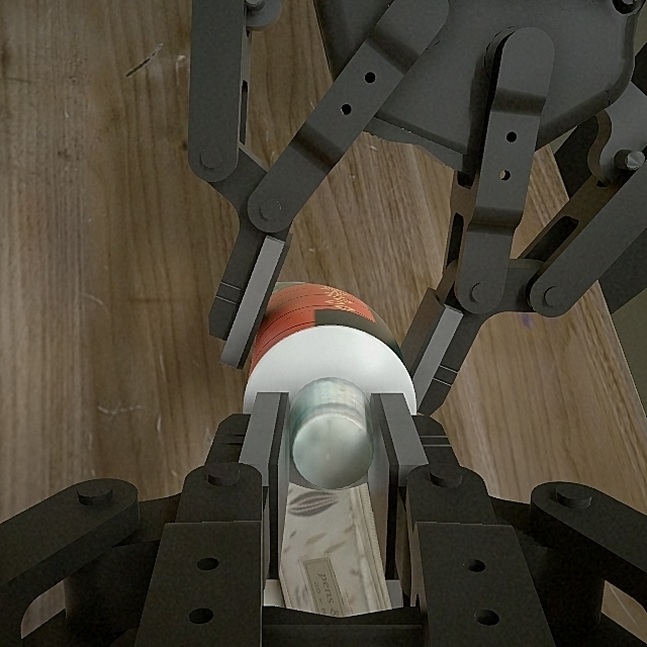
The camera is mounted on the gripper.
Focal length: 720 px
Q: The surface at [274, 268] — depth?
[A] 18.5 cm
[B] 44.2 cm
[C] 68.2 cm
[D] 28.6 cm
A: [A]
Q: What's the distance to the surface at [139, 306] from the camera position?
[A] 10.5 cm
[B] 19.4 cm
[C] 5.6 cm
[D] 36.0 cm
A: [D]
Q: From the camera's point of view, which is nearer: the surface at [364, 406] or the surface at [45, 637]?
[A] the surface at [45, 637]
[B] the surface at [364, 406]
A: [A]
